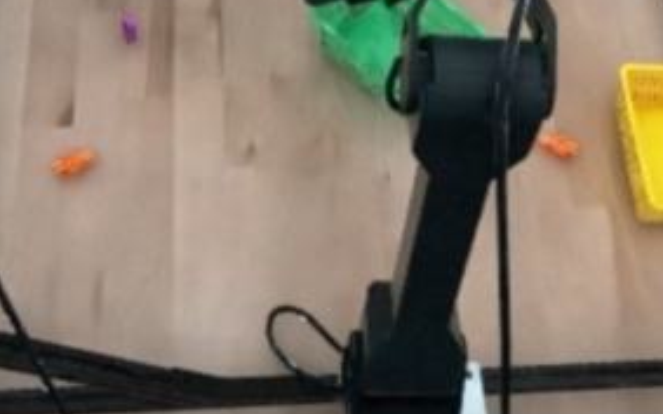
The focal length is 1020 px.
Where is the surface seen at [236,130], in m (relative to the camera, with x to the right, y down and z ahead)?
(-0.091, -0.073, 0.974)

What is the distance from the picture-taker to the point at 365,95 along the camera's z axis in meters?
1.005

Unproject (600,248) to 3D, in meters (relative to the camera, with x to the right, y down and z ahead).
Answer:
(0.253, 0.038, 0.964)

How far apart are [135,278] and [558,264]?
0.385 meters

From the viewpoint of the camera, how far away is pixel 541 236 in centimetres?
96.3

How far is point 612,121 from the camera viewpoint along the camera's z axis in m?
1.024

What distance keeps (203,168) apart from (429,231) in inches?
14.48

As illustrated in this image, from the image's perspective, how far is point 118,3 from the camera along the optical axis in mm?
1019

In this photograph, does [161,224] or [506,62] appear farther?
[161,224]

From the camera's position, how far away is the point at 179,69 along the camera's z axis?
995 mm

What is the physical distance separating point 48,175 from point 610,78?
22.38 inches

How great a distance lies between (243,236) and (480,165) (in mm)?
382

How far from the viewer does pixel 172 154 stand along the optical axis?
95.6 cm

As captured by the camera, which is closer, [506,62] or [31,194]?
[506,62]

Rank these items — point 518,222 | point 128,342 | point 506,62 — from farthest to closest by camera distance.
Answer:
point 518,222 → point 128,342 → point 506,62

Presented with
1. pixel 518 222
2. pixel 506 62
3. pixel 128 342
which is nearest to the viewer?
pixel 506 62

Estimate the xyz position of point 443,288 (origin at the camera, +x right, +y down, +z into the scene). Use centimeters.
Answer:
(7.4, 5.3, 68.0)

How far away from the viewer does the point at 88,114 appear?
37.94 inches

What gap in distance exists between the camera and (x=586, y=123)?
3.346ft

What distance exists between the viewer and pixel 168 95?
3.219ft

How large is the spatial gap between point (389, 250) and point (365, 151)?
102mm

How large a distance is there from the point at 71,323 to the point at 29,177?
14.5cm
